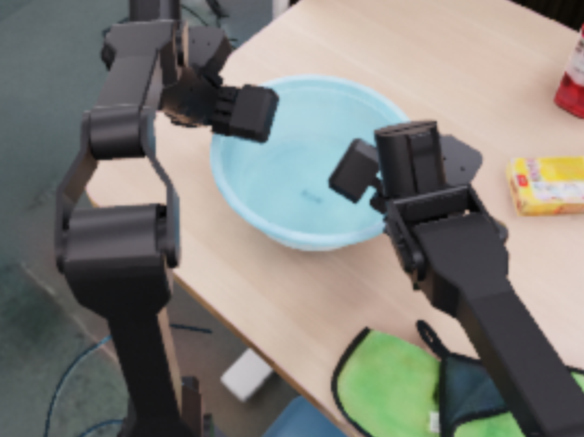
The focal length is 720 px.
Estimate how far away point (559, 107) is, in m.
1.007
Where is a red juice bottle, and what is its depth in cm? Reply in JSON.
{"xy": [578, 96], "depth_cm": 96.9}
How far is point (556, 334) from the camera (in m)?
0.814
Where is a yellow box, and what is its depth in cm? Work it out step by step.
Position in the image: (565, 184)
Edges: (577, 155), (579, 213)
Span in the image = √((579 − 577)² + (213 − 155)²) = 58 px
Physical span ≈ 7.7 cm
Distance = focal length × physical span / span in the image = 720 × 7.7 / 58 = 95.6 cm
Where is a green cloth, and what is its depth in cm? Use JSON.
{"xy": [481, 435], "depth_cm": 73.0}
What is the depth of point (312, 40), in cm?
114.2
